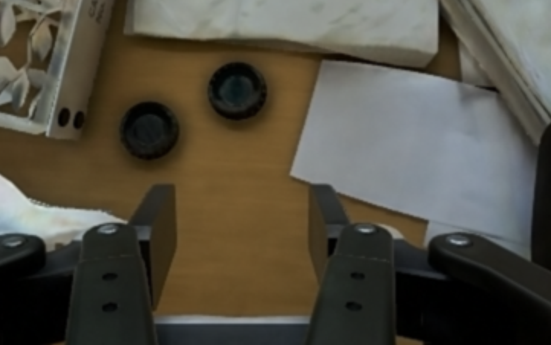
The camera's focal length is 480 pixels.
- the black disc at pixel (238, 89) depth estimate: 25.8 cm.
- d(the black disc at pixel (238, 89), the openwork rectangular holder at pixel (63, 106)): 8.9 cm.
- additional distance point (203, 306) beyond the openwork rectangular holder at pixel (63, 106): 3.6 cm.
- point (258, 171) depth value: 26.4 cm.
